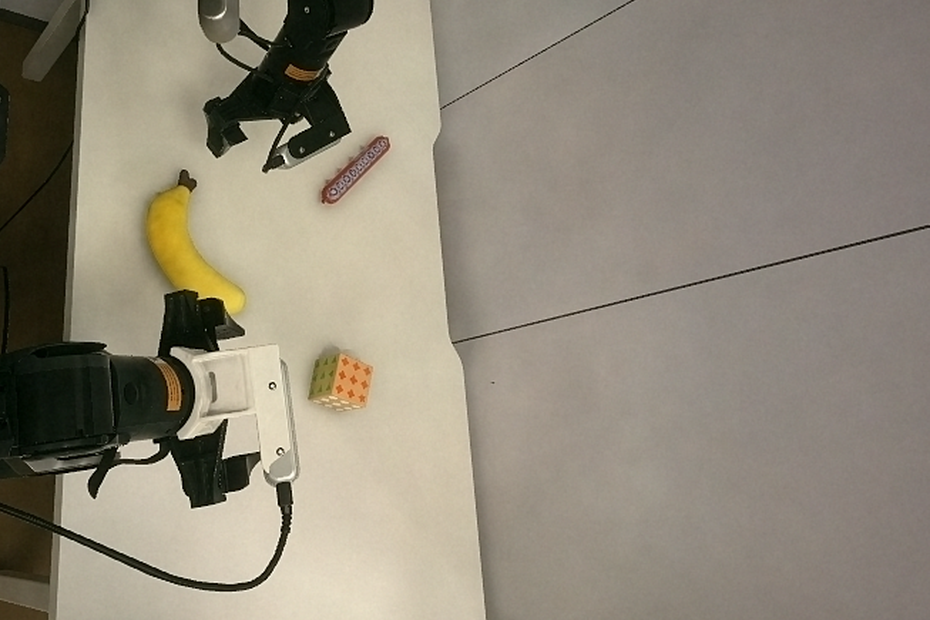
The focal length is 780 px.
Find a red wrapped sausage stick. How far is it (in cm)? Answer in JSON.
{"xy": [336, 184], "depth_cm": 111.2}
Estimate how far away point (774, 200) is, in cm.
87.9
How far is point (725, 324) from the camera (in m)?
0.904
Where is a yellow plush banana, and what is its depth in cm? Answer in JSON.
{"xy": [198, 275], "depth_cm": 91.5}
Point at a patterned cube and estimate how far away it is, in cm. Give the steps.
Location: (335, 388)
Endpoints: (312, 377), (368, 387)
Apparent size = √((368 - 312)² + (387 - 377)²) = 57 px
Physical size ≈ 7.6 cm
Depth = focal length · physical size / apparent size = 780 · 7.6 / 57 = 104.0 cm
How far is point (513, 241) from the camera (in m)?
1.174
